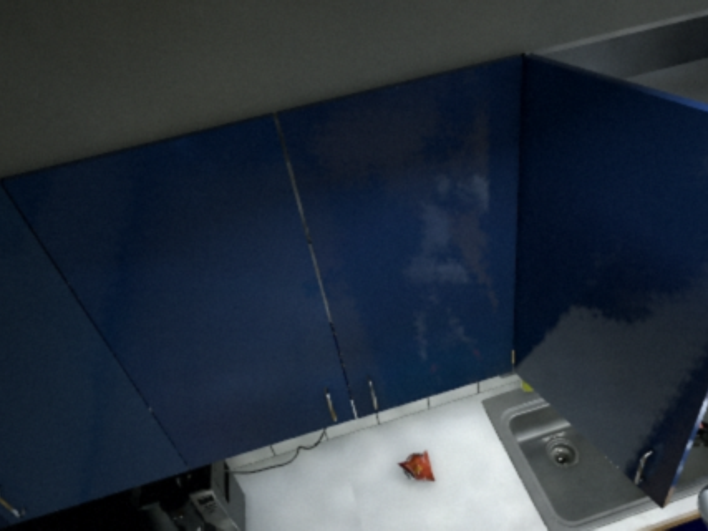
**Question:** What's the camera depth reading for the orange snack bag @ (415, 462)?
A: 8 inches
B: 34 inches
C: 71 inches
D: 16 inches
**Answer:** C

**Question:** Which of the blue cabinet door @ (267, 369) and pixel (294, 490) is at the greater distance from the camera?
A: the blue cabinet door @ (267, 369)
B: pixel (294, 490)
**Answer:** B

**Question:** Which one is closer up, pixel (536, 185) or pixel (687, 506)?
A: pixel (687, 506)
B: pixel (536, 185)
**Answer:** B

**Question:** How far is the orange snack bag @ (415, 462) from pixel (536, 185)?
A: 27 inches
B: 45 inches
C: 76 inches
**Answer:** B

